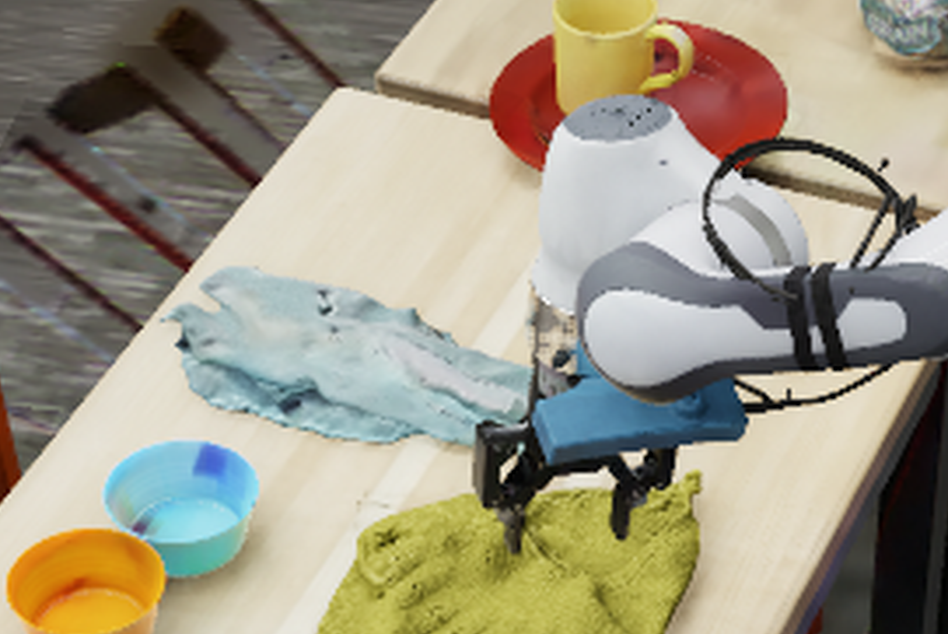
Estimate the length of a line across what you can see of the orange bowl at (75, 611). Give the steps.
True span: about 11.4 cm
Opposite edges: (6, 600), (160, 600)
Span in the image = 160 - 6 = 154 px
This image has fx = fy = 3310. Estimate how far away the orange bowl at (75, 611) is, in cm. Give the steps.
Depth = focal length * true span / span in the image = 3310 * 11.4 / 154 = 245.0 cm
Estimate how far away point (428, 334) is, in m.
2.692
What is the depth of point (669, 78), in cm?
285.9
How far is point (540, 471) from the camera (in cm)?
226.0
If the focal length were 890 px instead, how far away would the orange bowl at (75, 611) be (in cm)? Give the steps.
Depth = focal length * true span / span in the image = 890 * 11.4 / 154 = 65.9 cm
